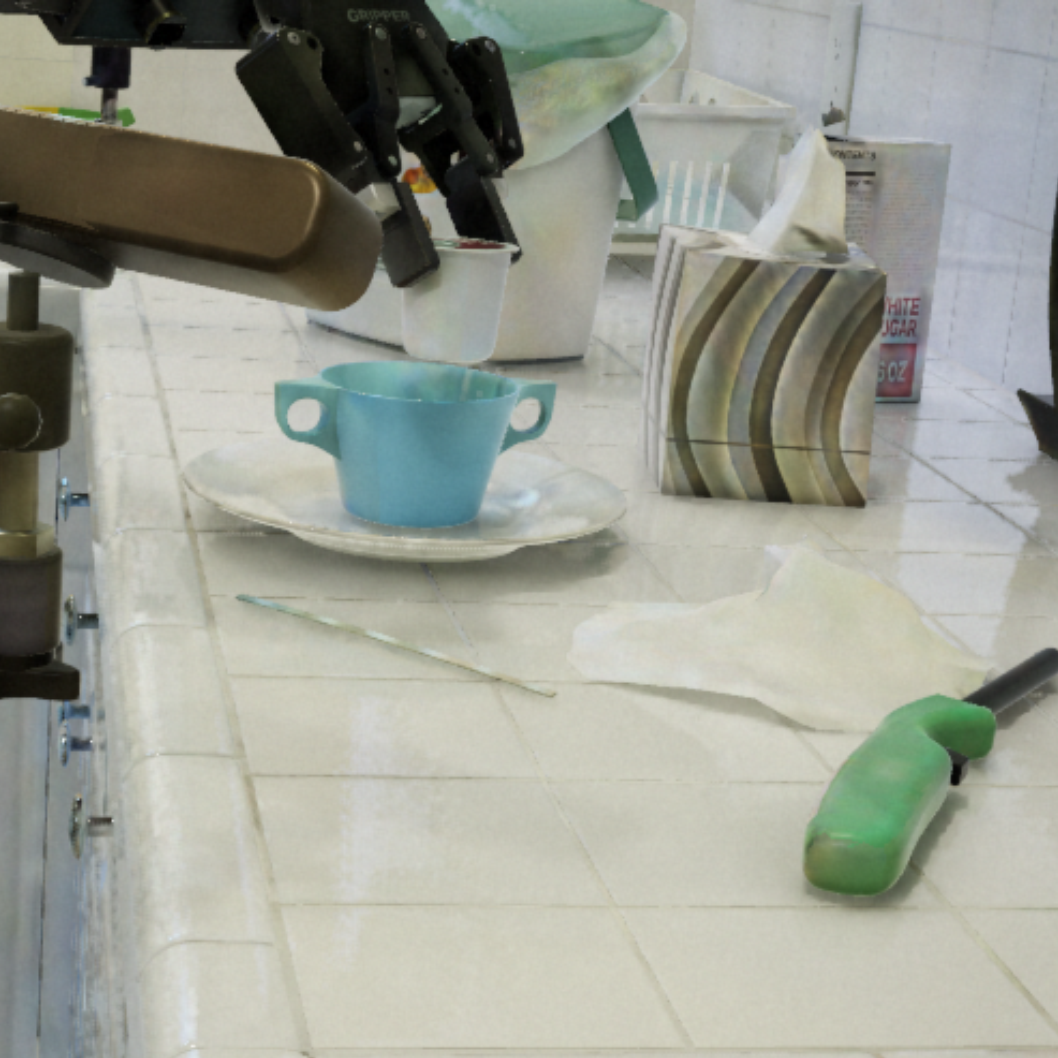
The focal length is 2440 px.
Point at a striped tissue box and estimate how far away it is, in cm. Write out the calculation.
Location: (754, 363)
Edge pixels: (749, 499), (772, 251)
Span in the image = √((772 − 749)² + (499 − 251)²) = 249 px
True span ≈ 13.1 cm
Distance from the camera = focal length × true span / span in the image = 2440 × 13.1 / 249 = 128.4 cm
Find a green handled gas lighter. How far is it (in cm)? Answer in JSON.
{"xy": [863, 803], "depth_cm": 79.6}
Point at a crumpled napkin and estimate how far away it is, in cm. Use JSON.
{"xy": [859, 659], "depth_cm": 96.9}
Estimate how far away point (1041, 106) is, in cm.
162.2
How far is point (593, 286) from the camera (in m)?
1.657
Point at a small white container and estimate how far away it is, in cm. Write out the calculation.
Location: (449, 310)
Edge pixels: (438, 360), (467, 238)
Span in the image = √((467 − 438)² + (360 − 238)²) = 125 px
True span ≈ 5.2 cm
Distance from the camera = focal length × true span / span in the image = 2440 × 5.2 / 125 = 101.5 cm
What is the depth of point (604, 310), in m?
1.898
